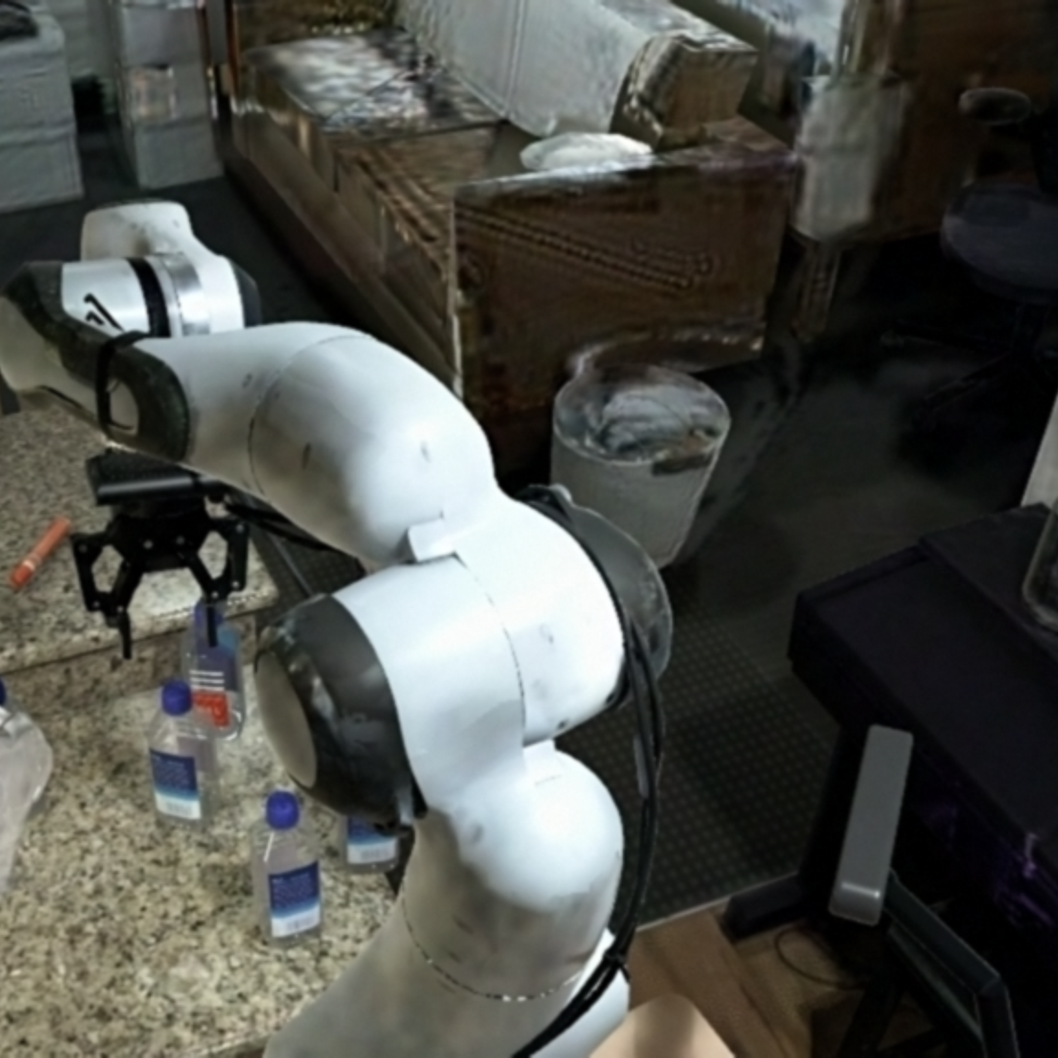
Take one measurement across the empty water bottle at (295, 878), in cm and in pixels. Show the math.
Physical size ≈ 6.9 cm
Edges: (251, 882), (321, 876)
Size in pixels = sqrt((321 - 251)^2 + (882 - 876)^2) = 70 px
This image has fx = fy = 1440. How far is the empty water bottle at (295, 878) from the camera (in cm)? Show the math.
Depth = focal length * physical size / size in pixels = 1440 * 6.9 / 70 = 141.9 cm
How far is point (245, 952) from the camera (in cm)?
140.9
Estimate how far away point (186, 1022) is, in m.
1.35
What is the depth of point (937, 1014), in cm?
183.1
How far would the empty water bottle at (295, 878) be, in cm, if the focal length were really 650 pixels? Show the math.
Depth = focal length * physical size / size in pixels = 650 * 6.9 / 70 = 64.1 cm
